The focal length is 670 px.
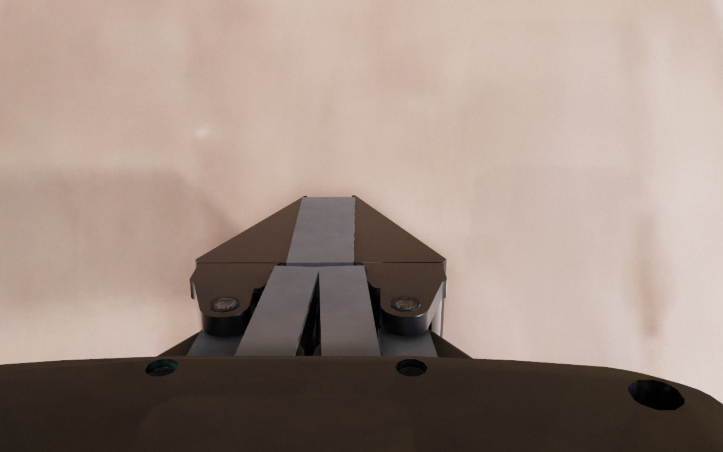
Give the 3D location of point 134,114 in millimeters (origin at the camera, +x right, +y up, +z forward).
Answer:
(-62, 30, 182)

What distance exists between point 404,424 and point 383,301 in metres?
0.050

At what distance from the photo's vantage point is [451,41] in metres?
0.185

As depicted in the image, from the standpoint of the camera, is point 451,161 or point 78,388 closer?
point 78,388

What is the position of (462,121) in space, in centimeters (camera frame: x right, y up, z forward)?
(2.7, 2.8, 18.1)

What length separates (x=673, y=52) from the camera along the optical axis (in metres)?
0.184

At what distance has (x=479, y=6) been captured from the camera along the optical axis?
7.37 inches

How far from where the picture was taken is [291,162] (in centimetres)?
17.9

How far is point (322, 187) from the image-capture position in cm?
17.7

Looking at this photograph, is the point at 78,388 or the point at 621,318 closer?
the point at 78,388

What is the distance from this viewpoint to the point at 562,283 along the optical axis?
6.77 inches

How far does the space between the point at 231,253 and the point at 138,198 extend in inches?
2.57

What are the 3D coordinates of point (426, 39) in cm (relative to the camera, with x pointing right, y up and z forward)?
(1.8, 5.2, 18.5)

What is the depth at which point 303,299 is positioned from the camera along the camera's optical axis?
0.106 meters

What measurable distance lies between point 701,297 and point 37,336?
0.170 meters

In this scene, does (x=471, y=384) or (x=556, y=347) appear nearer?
(x=471, y=384)

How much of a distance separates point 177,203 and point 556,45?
112 millimetres

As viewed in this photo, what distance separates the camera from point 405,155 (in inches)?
7.04

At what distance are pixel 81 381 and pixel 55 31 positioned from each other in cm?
15.4

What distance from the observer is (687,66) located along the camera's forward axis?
183 mm

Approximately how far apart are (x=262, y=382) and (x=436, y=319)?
2.24 inches
